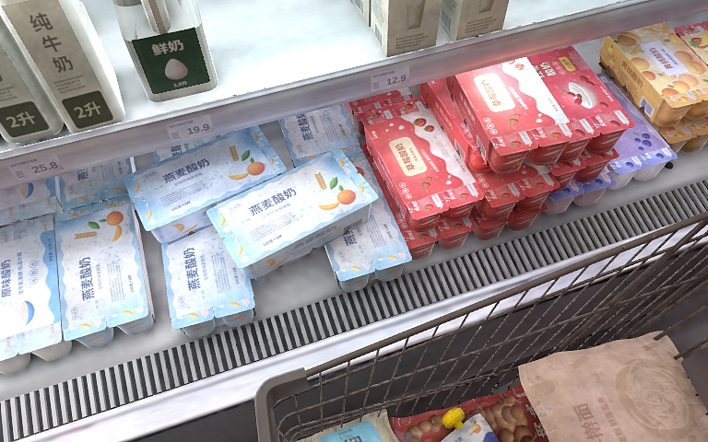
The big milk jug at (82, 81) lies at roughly 645 mm from the camera.
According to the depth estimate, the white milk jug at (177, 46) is 680 mm from the camera.
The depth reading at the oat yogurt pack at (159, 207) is 909 mm.
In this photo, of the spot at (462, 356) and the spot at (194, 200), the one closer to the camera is the spot at (462, 356).
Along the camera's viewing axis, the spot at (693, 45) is 1107 mm out.
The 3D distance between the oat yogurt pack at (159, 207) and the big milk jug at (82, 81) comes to 298 mm.
